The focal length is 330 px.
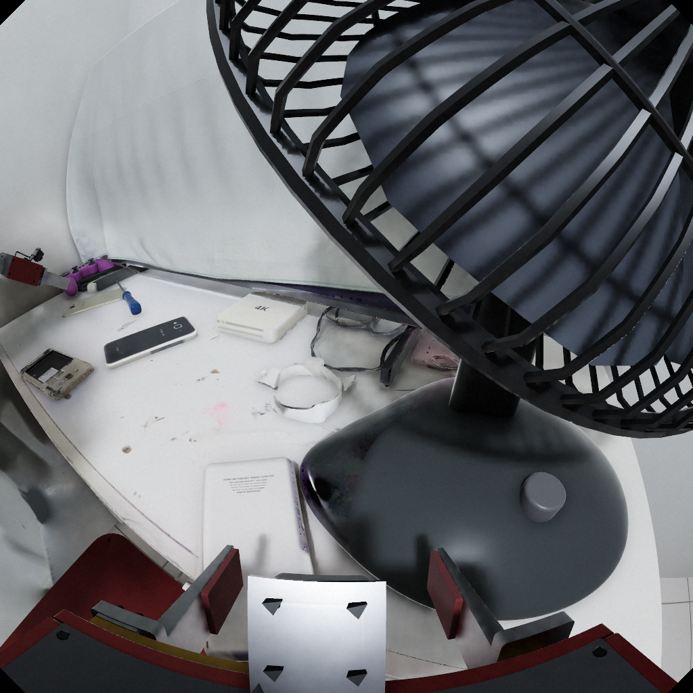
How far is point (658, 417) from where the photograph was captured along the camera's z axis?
7.2 cm

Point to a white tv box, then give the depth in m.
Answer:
(265, 323), 0.430 m

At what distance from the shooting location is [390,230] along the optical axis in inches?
13.63

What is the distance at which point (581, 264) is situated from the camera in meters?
0.081

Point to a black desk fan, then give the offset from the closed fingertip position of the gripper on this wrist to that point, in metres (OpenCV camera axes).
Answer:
(597, 171), offset (0.055, -0.143, -0.085)

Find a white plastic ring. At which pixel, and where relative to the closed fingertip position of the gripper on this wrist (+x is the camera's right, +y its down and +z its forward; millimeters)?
(321, 409), offset (-18, -48, 181)

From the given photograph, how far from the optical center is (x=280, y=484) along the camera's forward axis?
0.717 ft

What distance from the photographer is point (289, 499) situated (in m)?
0.209

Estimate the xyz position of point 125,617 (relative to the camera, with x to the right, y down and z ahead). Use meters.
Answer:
(-0.067, 0.082, 0.057)

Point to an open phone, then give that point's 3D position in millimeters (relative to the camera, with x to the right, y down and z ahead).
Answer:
(59, 377), at (-393, 43, 322)

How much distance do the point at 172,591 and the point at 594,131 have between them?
2.784 ft

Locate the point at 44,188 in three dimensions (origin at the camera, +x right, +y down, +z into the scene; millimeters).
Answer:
(-719, -376, 469)

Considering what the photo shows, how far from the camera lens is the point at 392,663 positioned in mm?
128

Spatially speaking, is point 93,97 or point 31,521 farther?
point 31,521

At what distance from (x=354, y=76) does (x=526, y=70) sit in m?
0.061

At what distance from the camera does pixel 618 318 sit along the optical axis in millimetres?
81

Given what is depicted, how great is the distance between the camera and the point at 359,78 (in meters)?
0.086

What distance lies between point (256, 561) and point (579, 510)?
22.6 cm

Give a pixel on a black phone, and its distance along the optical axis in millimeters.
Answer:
(173,336), 418 millimeters

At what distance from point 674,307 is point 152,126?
662mm

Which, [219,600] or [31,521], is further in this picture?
[31,521]

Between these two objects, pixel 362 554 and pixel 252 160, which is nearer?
pixel 362 554
